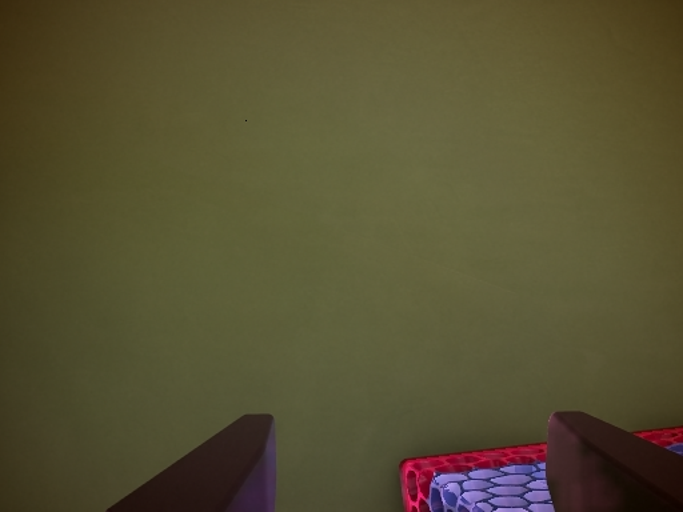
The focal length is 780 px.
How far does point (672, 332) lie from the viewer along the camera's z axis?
0.354m

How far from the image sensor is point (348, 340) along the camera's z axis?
34.3 cm

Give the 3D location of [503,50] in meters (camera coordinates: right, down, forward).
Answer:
(0.081, -0.104, 0.390)

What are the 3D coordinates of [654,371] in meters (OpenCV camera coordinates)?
(0.140, 0.052, 0.348)

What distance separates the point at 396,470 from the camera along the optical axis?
329 millimetres

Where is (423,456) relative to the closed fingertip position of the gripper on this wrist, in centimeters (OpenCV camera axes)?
(2.5, 5.9, 22.4)

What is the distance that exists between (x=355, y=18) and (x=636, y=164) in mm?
156

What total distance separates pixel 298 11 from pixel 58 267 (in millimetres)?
171

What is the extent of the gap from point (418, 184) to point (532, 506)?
0.543 ft

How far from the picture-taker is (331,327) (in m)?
0.345

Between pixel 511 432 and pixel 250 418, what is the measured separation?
258 mm

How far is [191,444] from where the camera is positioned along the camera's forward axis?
32.7 cm

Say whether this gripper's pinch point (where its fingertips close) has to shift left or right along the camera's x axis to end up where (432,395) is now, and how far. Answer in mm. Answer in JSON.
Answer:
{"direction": "right", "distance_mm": 30}

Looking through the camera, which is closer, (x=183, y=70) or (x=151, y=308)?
(x=151, y=308)

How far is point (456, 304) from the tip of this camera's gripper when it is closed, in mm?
249

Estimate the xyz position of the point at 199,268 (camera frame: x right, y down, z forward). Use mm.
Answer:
(-64, 6, 348)

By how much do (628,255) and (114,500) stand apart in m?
0.253

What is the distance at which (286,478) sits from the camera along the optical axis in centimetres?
32.5

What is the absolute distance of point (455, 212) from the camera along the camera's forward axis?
364mm

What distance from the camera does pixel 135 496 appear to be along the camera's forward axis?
73 millimetres

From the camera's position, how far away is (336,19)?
38.9 centimetres

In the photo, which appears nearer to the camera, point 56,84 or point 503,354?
point 503,354

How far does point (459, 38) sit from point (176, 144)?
0.151 metres

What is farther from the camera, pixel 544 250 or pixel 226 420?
pixel 544 250

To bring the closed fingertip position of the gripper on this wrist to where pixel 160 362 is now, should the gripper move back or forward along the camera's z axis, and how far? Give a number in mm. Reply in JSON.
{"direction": "forward", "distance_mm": 230}
